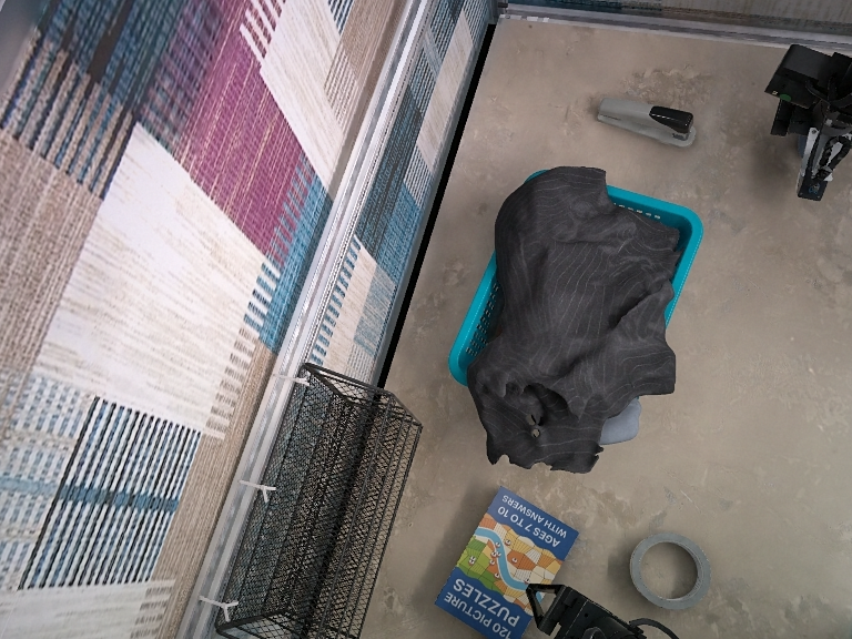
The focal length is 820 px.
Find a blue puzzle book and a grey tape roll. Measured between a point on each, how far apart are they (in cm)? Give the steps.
Blue puzzle book: pixel (507, 557), depth ≈ 117.3 cm
Grey tape roll: pixel (686, 601), depth ≈ 108.4 cm
Gap across the image ≈ 22.0 cm
Depth gap = 117.3 − 108.4 = 8.9 cm
Distance = √(gap across the image² + depth gap²) = √(22.0² + 8.9²) = 23.7 cm
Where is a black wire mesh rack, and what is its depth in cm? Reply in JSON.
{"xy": [237, 624], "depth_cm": 97.8}
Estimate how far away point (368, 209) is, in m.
1.20
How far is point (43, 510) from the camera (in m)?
0.64
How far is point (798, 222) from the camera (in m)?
1.21
